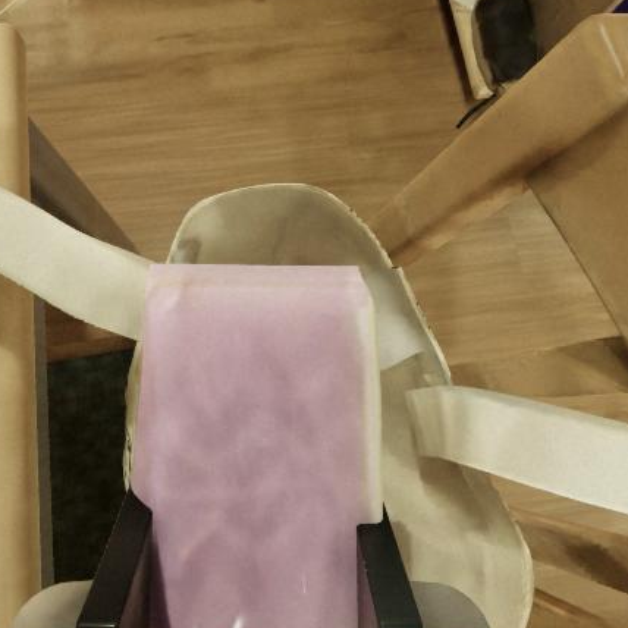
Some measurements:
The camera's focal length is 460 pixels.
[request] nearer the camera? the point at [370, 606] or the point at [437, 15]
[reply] the point at [370, 606]
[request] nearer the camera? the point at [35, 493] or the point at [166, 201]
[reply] the point at [35, 493]
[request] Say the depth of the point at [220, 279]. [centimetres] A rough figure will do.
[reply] approx. 10 cm
